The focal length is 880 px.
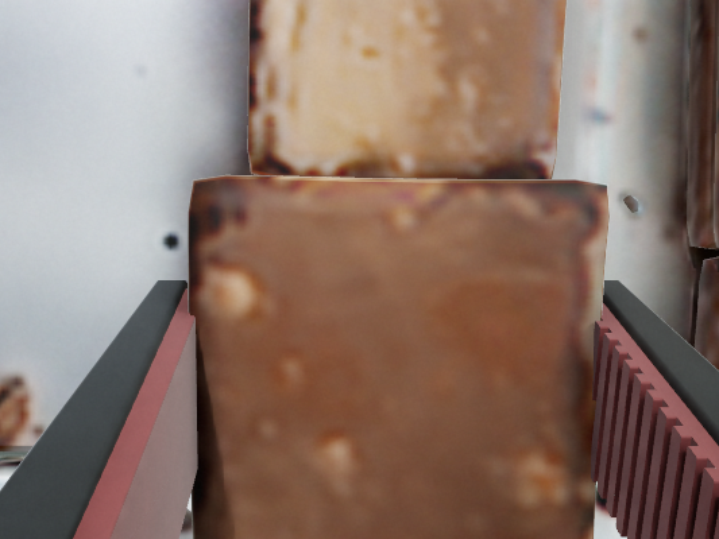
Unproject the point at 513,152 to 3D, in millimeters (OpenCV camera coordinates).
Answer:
(28, -21, 160)

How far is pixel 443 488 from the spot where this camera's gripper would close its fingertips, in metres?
0.03

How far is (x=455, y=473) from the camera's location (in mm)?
121

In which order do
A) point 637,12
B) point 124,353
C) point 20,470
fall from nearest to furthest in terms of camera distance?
point 20,470 < point 124,353 < point 637,12

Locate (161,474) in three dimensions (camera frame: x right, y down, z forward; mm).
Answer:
(-22, 23, 96)

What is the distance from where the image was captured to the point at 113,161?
0.592ft

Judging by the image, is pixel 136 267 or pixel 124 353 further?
pixel 136 267

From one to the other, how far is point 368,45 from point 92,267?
74mm

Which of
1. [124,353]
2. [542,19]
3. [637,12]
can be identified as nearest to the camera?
[124,353]

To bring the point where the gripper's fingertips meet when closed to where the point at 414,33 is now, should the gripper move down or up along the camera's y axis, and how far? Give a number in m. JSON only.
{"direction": "up", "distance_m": 0.055}

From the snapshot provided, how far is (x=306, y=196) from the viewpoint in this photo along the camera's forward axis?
0.12 meters

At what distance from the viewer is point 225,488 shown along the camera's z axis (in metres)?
0.12

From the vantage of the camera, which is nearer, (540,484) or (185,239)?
(540,484)

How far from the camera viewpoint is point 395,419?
12.1cm

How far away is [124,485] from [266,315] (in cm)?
4.2

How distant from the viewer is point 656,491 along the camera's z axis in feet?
0.32

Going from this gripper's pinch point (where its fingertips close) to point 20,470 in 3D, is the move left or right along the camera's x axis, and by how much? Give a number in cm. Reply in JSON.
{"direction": "left", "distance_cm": 3.6}

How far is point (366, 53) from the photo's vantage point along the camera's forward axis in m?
0.16

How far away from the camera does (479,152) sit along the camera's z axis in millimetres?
160

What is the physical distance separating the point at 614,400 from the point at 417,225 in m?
0.03

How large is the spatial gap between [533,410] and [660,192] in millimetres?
82

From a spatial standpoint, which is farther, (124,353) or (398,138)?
(398,138)

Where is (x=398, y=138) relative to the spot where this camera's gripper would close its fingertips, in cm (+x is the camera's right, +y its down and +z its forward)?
(0.3, -3.6, 2.4)

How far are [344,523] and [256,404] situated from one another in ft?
0.07

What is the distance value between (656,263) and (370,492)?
0.306 feet

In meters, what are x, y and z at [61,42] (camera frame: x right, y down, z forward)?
(-0.061, -0.047, 0.178)

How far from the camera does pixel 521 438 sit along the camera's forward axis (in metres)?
0.12
